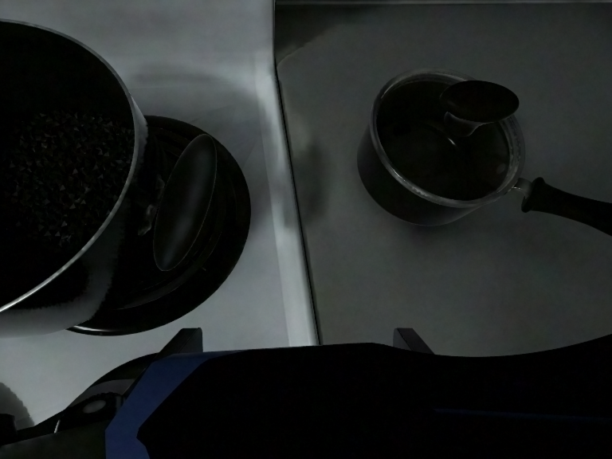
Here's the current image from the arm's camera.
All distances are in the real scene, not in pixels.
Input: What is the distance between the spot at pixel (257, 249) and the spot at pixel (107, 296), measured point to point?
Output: approximately 0.133m
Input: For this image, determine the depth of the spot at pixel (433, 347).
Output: approximately 0.289m
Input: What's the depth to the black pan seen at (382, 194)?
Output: approximately 0.293m
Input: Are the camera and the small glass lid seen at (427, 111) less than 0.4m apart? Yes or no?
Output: yes
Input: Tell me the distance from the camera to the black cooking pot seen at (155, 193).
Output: approximately 0.207m
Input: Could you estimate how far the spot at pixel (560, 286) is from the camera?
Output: approximately 0.324m
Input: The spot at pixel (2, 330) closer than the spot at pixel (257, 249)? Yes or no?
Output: yes
